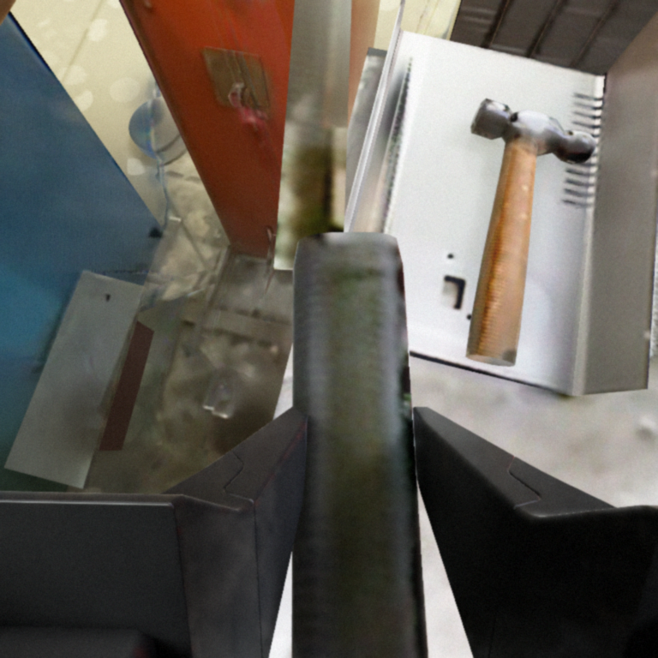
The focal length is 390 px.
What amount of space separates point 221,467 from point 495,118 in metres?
0.29

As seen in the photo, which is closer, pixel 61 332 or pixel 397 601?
pixel 397 601

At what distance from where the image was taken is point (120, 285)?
0.83 metres

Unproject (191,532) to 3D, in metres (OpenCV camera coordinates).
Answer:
(-0.013, 0.020, 0.038)

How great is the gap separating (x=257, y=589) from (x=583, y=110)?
374 millimetres

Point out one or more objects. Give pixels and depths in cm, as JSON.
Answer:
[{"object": "hammer", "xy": [505, 237], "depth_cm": 25.0}]

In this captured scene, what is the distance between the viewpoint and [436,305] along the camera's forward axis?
0.26 meters

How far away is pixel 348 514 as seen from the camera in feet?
0.30

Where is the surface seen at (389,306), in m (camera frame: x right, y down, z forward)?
(0.016, -0.006, 0.104)

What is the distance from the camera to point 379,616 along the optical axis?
8.7cm

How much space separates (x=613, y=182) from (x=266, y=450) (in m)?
0.30

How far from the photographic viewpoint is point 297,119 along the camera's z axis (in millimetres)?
139

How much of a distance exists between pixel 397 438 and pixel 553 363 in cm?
20.2

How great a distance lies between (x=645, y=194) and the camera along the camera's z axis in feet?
0.74

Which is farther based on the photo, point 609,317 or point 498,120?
point 498,120

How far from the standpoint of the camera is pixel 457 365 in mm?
251

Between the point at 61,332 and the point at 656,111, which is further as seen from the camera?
the point at 61,332

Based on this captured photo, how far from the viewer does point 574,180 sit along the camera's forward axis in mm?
282
